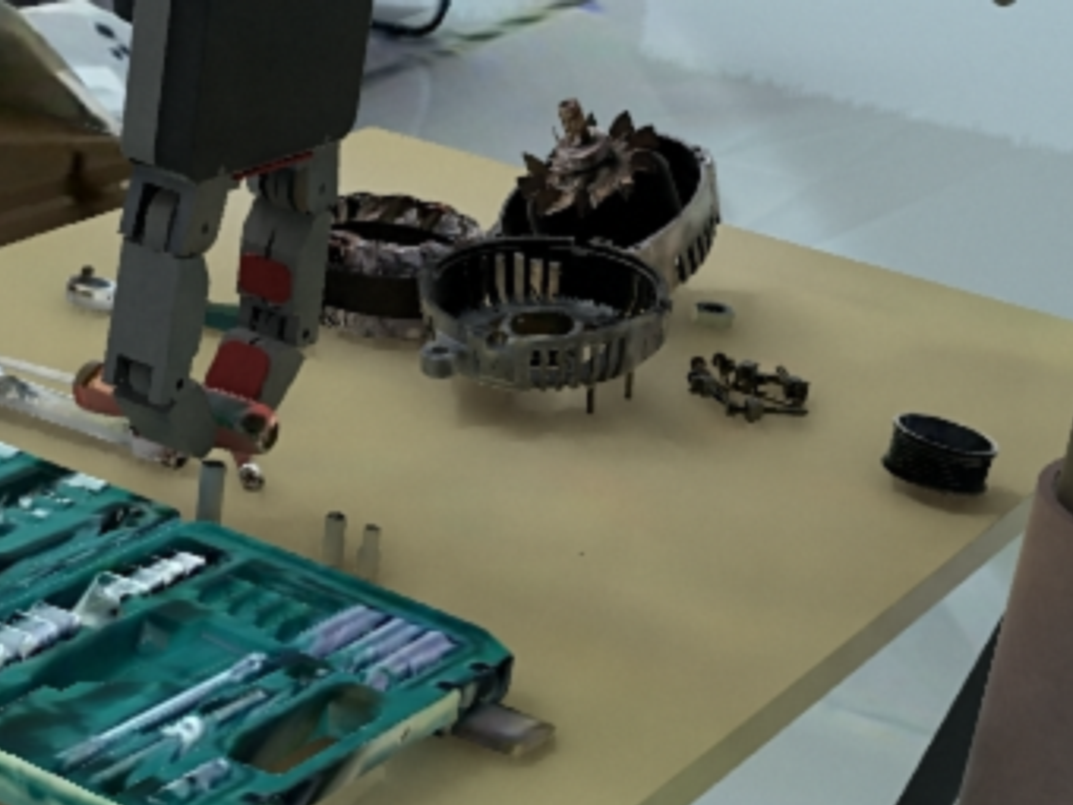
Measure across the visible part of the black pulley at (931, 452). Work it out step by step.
Real size ≈ 5.5 cm
Edge pixels: (890, 440), (987, 470)
Size in the image = sqrt((987 - 890)^2 + (470 - 440)^2) = 102 px
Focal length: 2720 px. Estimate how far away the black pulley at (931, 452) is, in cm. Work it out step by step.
Distance from the camera = focal length * real size / size in the image = 2720 * 5.5 / 102 = 146.7 cm
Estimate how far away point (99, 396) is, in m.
1.386
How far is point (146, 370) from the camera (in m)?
1.300
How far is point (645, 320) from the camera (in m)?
1.544
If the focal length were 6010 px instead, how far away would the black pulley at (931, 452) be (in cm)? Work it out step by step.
Distance from the camera = focal length * real size / size in the image = 6010 * 5.5 / 102 = 324.1 cm
